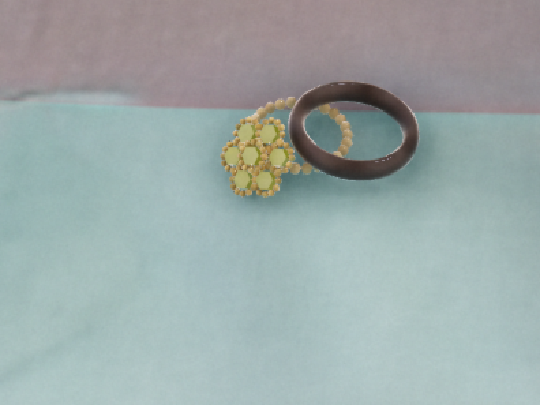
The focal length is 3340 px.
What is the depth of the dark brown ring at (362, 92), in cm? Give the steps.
Real size ≈ 2.3 cm
Opposite edges: (289, 114), (417, 146)
Size in pixels = √((417 - 289)² + (146 - 114)²) = 132 px
Depth = focal length · real size / size in pixels = 3340 · 2.3 / 132 = 58.2 cm
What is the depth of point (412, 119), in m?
0.576
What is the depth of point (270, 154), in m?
0.570
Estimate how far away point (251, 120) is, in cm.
57.4
